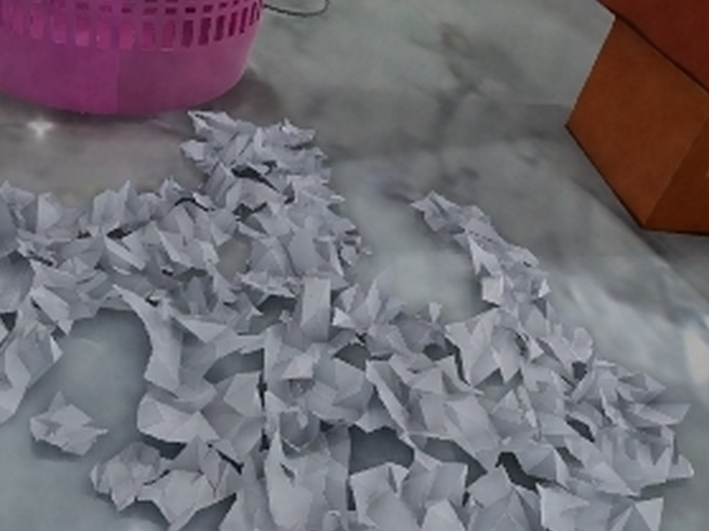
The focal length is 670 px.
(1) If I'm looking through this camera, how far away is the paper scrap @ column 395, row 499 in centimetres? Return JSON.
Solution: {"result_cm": 34.0}
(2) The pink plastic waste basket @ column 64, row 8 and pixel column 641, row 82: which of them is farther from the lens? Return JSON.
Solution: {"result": "pixel column 641, row 82"}
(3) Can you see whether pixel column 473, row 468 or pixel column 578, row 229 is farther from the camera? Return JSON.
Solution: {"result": "pixel column 578, row 229"}
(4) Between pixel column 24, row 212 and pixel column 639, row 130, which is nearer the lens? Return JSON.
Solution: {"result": "pixel column 24, row 212"}
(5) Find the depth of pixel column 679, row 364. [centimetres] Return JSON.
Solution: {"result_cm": 48.0}
